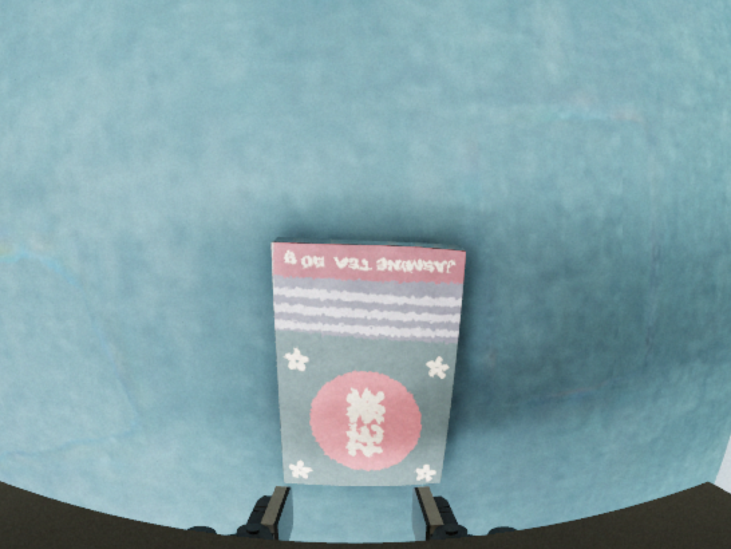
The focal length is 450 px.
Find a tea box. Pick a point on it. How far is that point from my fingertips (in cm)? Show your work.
Where the fingertips would meet: pixel (352, 509), depth ≈ 17.2 cm
Tea box: pixel (356, 372), depth ≈ 22.6 cm
Forward = object depth − fingertip depth = 22.6 − 17.2 = 5.4 cm
Right of the fingertips ≈ 0.2 cm
Down from the fingertips ≈ -4.9 cm
Distance = √(forward² + right² + down²) = √(5.4² + 0.2² + (-4.9)²) = 7.3 cm
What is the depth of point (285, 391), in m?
0.228
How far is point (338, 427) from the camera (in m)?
0.231
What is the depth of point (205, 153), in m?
0.227
